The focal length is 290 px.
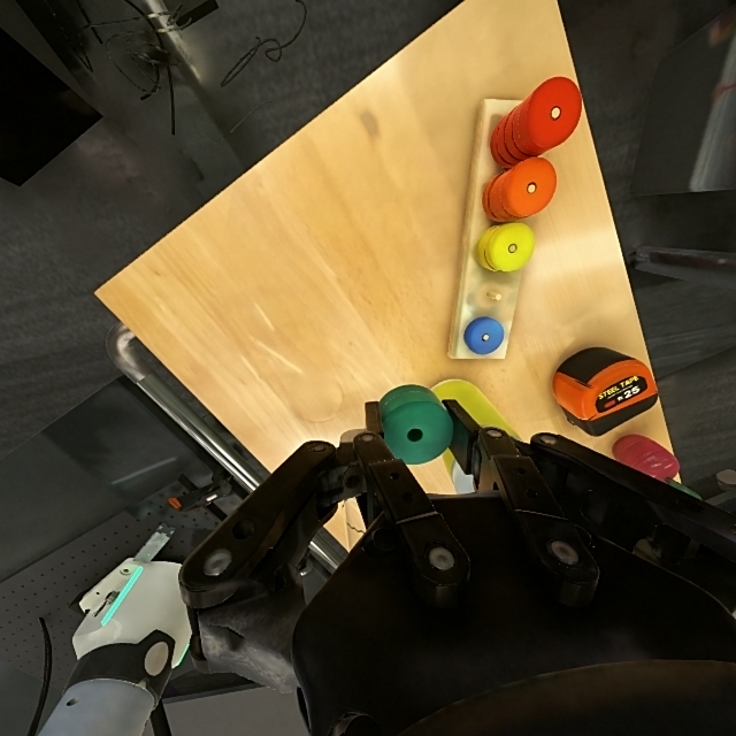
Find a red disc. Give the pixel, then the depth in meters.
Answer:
(550, 92), 0.186 meters

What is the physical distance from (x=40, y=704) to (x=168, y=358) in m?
0.586

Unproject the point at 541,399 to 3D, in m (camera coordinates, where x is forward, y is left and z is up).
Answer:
(0.344, -0.204, -0.037)

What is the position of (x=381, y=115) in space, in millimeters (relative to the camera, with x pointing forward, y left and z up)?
(237, -11, 205)

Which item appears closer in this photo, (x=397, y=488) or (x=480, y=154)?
(x=397, y=488)

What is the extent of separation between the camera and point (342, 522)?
1.321 feet

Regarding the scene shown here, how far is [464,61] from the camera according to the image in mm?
227

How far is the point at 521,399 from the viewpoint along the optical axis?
1.126 feet

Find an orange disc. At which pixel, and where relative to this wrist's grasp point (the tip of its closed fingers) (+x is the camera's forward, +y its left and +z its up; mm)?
(518,199), offset (56, -89, 153)

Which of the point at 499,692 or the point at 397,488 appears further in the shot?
the point at 397,488

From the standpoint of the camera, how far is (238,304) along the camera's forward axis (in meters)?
0.287

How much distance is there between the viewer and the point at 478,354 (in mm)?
307

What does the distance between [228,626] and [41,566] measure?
0.767 m

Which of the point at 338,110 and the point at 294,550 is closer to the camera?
the point at 294,550

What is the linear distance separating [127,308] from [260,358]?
13.2cm

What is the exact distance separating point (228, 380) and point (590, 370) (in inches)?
14.68

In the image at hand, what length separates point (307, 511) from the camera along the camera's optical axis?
0.090 metres

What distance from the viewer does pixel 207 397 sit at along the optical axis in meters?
0.322

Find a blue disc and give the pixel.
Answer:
(478, 343)

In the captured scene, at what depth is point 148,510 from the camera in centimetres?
48.1
